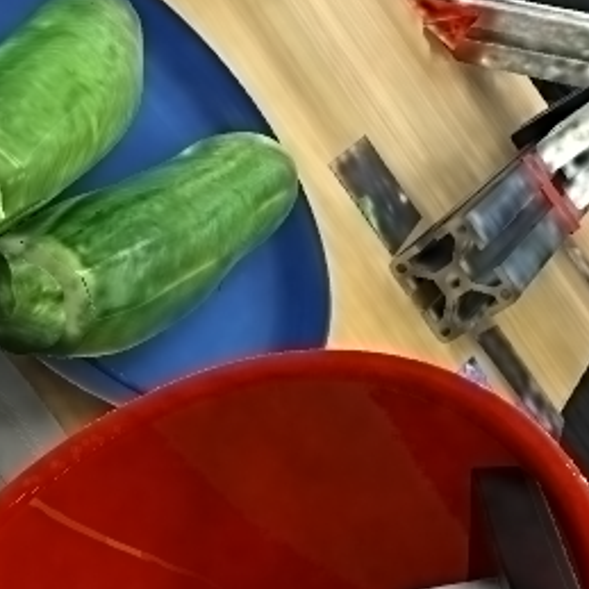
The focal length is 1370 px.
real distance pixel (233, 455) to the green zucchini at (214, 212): 0.198 m
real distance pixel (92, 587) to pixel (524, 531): 0.083 m
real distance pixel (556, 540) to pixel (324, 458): 0.060 m
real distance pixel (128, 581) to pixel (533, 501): 0.078 m
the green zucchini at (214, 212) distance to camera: 0.396 m
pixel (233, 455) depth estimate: 0.205 m
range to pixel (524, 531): 0.149 m
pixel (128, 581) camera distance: 0.210 m
